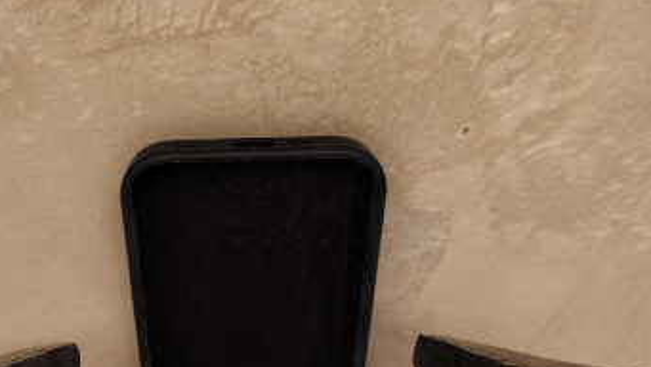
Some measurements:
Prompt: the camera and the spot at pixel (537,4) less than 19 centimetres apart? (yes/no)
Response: Yes

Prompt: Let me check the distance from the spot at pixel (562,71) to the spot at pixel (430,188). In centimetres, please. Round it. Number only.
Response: 5

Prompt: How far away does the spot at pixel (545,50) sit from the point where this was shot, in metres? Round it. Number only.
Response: 0.14

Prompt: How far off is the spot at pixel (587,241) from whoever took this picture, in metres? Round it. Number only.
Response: 0.18

